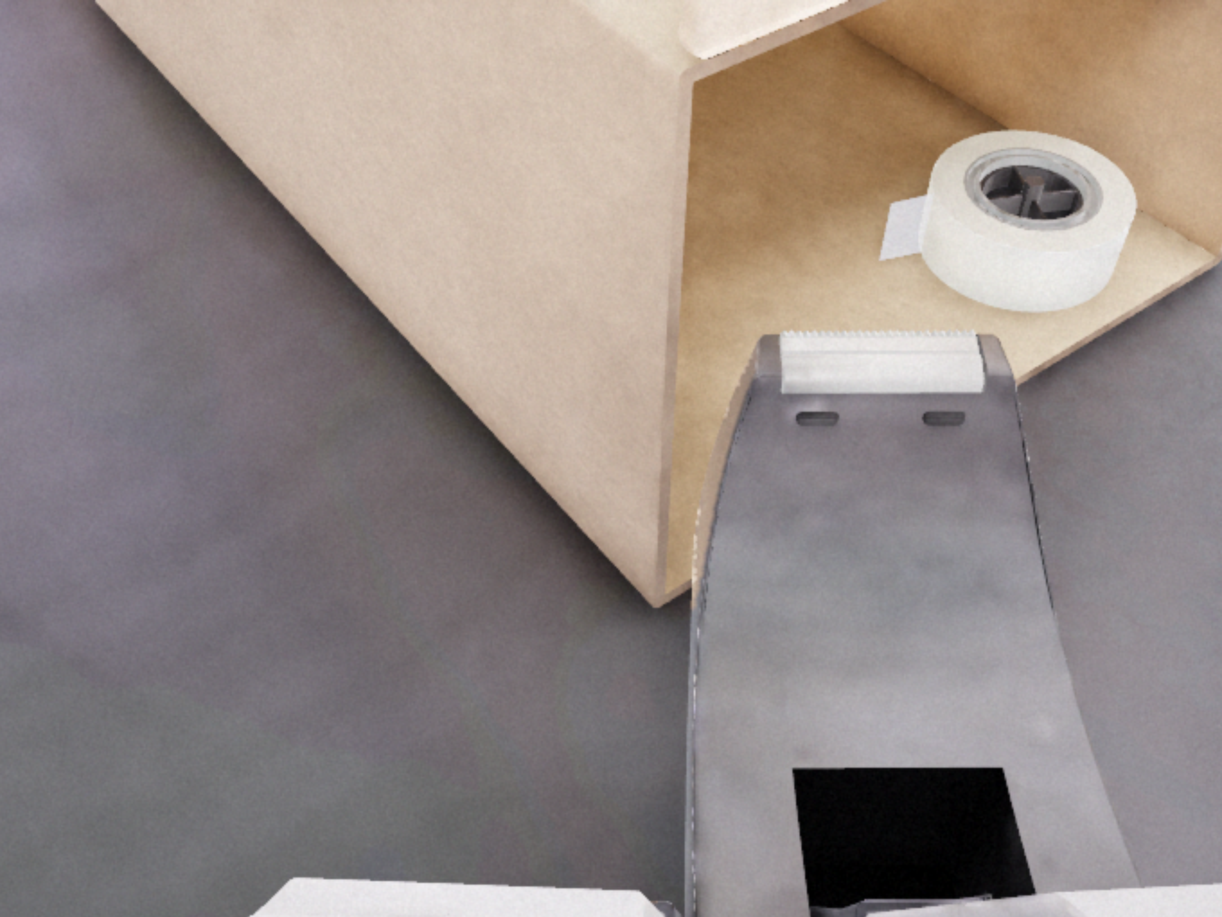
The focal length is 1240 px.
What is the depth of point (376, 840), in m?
0.224
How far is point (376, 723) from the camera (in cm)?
23.9
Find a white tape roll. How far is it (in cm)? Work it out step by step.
Location: (1021, 245)
Opposite edges: (929, 184), (1118, 256)
Size in pixels = sqrt((1118 - 929)^2 + (256 - 184)^2) = 202 px
True size ≈ 4.9 cm
Depth = focal length * true size / size in pixels = 1240 * 4.9 / 202 = 30.1 cm
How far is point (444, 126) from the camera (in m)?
0.226
